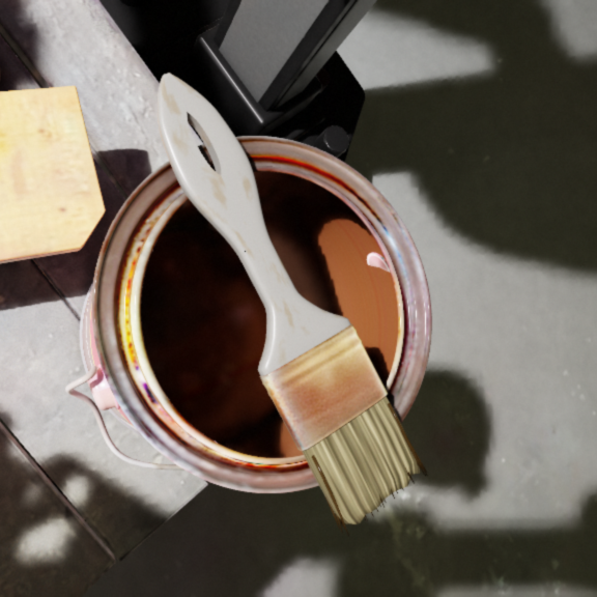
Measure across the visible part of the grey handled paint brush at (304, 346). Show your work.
Actual size ≈ 22.3 cm
Edges: (162, 76), (386, 502)
Size in pixels = √((386 − 162)² + (502 − 76)²) = 481 px
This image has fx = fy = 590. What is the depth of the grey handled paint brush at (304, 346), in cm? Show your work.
Depth = focal length × actual size ÷ size in pixels = 590 × 22.3 ÷ 481 = 27.4 cm
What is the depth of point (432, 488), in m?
1.45
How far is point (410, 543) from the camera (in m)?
1.41
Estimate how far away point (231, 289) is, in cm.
46.3
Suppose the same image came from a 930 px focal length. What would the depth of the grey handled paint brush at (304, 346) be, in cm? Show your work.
Depth = focal length × actual size ÷ size in pixels = 930 × 22.3 ÷ 481 = 43.1 cm
